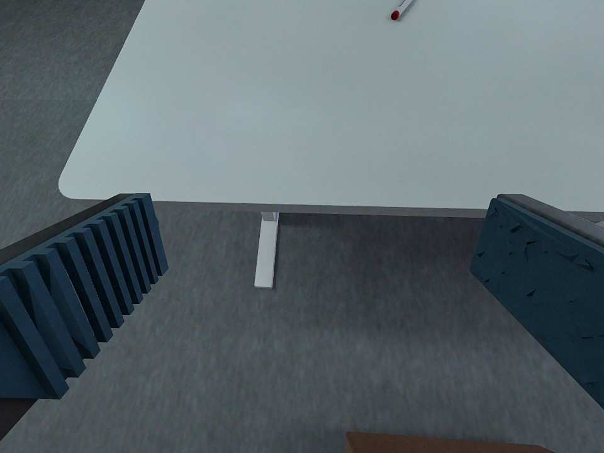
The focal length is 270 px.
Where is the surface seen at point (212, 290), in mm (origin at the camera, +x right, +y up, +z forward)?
(-361, -257, 1051)

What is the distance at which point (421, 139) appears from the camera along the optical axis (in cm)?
38.6

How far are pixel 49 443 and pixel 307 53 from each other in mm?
1382

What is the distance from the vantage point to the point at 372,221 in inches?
45.84

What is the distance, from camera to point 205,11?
52.7 centimetres

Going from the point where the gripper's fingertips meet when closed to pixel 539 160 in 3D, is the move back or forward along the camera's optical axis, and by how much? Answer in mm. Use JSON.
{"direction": "forward", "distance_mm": 292}

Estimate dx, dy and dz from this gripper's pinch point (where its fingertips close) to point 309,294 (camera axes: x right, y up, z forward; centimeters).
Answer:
(2.0, -26.1, 96.7)

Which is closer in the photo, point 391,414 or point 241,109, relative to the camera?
point 241,109

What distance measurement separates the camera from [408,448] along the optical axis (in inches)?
27.53

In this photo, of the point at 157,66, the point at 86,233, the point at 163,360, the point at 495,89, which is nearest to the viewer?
the point at 86,233

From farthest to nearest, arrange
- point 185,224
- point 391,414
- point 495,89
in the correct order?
point 185,224 → point 391,414 → point 495,89

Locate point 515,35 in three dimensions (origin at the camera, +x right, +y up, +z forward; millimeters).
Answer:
(362, 326, 473)

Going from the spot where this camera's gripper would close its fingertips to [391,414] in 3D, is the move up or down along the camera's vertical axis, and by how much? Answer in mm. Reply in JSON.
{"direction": "down", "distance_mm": 609}

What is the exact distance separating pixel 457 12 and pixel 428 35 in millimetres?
88

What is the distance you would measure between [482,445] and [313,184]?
3.017 ft

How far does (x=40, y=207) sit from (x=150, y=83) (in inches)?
49.60

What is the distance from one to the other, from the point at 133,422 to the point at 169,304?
0.388m

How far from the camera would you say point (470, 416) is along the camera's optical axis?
2.892ft

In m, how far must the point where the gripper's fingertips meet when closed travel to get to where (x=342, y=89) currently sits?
0.422

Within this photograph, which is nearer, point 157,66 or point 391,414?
point 157,66

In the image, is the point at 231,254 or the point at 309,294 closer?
the point at 309,294

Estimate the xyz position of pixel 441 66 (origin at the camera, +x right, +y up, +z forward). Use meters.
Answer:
(0.224, 0.260, 0.446)

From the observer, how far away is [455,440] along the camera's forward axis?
2.613ft

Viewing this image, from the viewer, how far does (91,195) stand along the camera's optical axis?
1.171 feet

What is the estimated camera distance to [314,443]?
2.799 ft

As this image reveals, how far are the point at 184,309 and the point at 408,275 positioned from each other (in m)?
0.884

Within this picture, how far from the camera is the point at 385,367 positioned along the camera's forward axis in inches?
36.98
